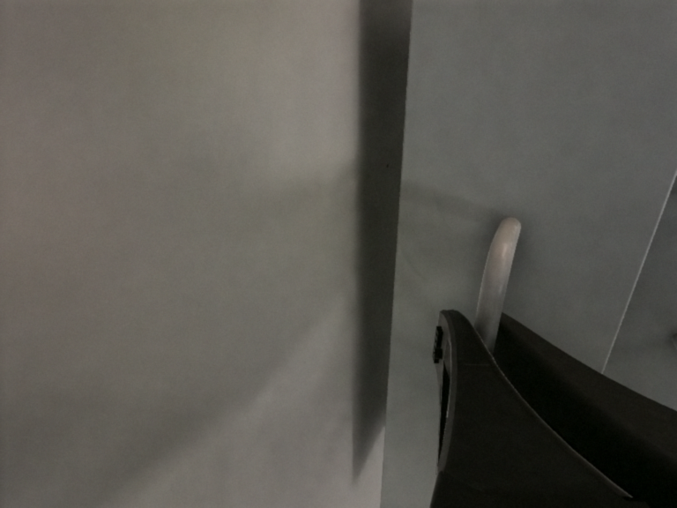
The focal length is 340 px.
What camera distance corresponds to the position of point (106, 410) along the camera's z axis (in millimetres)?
67

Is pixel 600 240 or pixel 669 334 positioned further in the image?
pixel 669 334

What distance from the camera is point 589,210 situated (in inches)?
3.84

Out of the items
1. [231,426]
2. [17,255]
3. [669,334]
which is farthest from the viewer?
[669,334]

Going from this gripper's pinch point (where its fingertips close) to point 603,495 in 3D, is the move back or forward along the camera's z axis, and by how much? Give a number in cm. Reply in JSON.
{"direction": "back", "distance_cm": 7.1}

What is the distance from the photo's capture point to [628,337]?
0.166 m

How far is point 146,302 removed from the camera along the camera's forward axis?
0.229 ft

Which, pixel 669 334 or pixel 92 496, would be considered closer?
pixel 92 496

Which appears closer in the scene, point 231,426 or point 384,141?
point 231,426

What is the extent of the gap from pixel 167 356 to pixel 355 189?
0.306 feet

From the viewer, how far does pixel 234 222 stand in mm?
86

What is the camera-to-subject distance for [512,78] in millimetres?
96

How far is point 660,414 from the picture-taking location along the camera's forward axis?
59 millimetres

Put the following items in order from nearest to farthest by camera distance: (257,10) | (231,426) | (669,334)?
(257,10) → (231,426) → (669,334)

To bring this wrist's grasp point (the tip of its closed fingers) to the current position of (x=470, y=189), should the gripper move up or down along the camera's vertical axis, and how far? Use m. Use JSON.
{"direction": "up", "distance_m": 0.047}

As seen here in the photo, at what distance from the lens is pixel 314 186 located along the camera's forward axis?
0.376 feet

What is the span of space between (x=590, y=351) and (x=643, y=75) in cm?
8.0

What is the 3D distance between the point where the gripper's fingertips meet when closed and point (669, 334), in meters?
0.121

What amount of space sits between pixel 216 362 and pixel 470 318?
8.9 cm

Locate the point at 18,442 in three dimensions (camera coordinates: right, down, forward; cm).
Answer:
(-5.1, 3.0, 5.5)

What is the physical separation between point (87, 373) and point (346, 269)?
10.0cm

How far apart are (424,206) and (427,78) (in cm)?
4.1

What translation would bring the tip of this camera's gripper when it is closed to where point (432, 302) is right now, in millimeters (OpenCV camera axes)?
(-5, -7, 23)

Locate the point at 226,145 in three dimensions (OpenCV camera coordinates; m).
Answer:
(-0.026, -0.025, 0.080)

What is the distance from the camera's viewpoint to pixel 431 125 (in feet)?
0.364

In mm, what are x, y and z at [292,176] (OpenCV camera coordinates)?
(-14, -23, 103)

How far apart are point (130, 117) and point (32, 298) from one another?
3.4 centimetres
